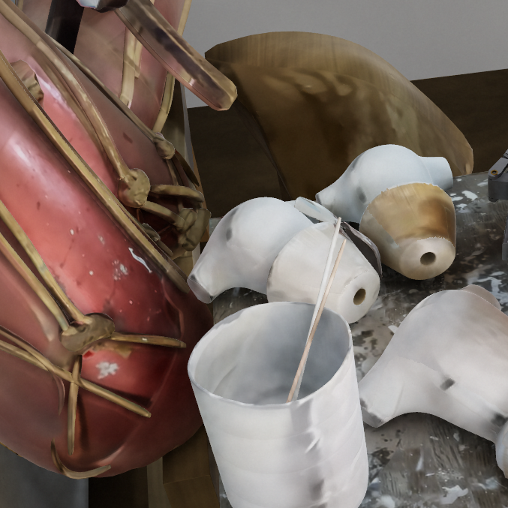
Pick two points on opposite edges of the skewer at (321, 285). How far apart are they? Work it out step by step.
True size ~ 7.1 cm
Opposite edges: (311, 329), (339, 217)
Size in the image = sqrt((339 - 311)**2 + (329 - 217)**2) = 115 px
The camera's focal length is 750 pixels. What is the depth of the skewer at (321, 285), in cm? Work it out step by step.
Distance = focal length * true size / size in the image = 750 * 7.1 / 115 = 46.3 cm
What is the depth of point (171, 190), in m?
0.919
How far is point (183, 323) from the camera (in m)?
0.731
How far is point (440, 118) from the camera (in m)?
1.229
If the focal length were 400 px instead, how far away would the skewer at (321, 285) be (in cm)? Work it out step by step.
Distance = focal length * true size / size in the image = 400 * 7.1 / 115 = 24.7 cm
